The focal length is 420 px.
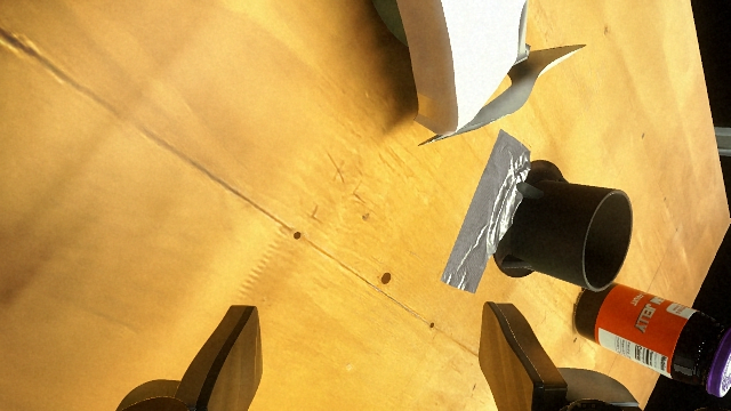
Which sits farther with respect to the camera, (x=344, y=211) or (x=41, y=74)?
(x=344, y=211)

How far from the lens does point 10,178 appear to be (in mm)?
158

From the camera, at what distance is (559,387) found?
0.081 metres

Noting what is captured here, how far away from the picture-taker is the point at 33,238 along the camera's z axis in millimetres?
166

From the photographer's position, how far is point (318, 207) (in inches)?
9.49

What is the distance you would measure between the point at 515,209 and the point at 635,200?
0.253 metres

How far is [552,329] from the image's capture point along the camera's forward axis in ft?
1.461

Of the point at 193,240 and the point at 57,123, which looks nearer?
the point at 57,123

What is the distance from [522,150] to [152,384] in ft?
1.048

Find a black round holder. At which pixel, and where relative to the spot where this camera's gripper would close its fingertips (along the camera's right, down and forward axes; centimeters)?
[552,232], offset (13.7, -1.5, 19.2)

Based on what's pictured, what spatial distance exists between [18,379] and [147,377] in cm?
5.0

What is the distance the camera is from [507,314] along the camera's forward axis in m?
0.107

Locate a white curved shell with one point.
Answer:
(472, 48)

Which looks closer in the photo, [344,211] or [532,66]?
[344,211]

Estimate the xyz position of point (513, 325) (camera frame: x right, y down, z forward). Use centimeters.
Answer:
(3.6, 2.9, 10.2)

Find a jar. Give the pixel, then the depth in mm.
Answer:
(609, 323), 432 mm

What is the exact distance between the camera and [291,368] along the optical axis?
0.837 ft

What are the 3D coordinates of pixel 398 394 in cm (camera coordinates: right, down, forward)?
(2.5, 14.3, 32.0)

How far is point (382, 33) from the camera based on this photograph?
0.241 m
